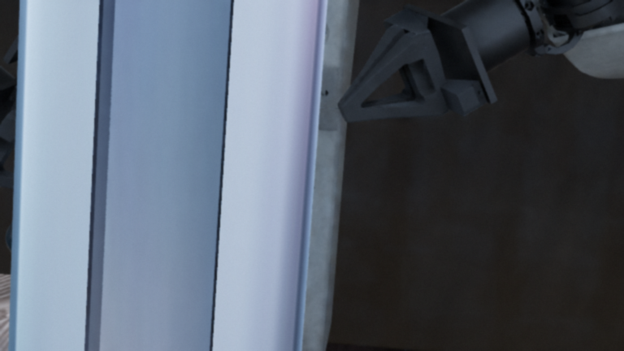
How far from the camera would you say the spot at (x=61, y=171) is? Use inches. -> ~33.2 in
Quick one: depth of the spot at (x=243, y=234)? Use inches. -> ~33.2 in
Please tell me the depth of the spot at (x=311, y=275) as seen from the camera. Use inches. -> ~77.2 in
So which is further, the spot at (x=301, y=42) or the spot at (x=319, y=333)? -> the spot at (x=319, y=333)
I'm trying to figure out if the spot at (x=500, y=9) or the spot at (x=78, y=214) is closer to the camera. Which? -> the spot at (x=78, y=214)
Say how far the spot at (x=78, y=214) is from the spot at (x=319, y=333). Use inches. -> ~45.2 in
